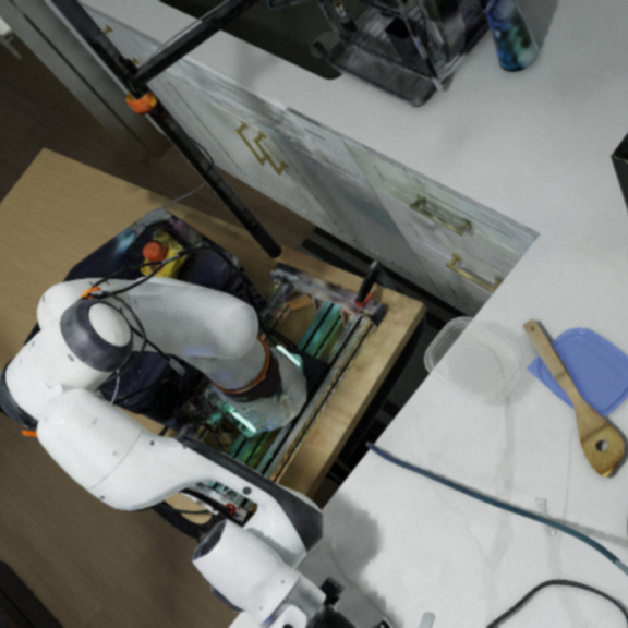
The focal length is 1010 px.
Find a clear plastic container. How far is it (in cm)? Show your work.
Pixel: (466, 353)
Edge pixels: (437, 335), (513, 385)
Apparent size = sqrt((513 - 437)**2 + (385 - 335)**2) = 91 px
Real size ~ 15.1 cm
Depth = focal length * real size / apparent size = 1010 * 15.1 / 91 = 167.6 cm
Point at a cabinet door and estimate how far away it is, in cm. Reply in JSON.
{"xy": [322, 189], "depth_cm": 261.9}
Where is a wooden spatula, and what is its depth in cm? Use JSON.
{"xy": [591, 436], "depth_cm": 153.4}
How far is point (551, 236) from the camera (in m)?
1.75
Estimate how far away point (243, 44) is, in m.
2.30
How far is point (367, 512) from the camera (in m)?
1.62
